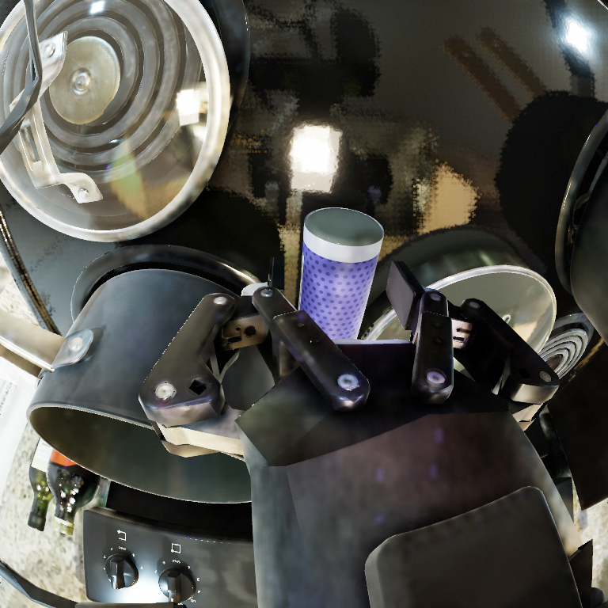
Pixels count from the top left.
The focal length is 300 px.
| the spot at pixel (460, 241) L-R distance from jaws | Right: 4in |
| fingertips → the spot at pixel (460, 44) | 6in |
| fingertip-to-spot at pixel (283, 36) lateral offset | Left: 1in |
| axial distance tip to the spot at pixel (460, 241) | 1in |
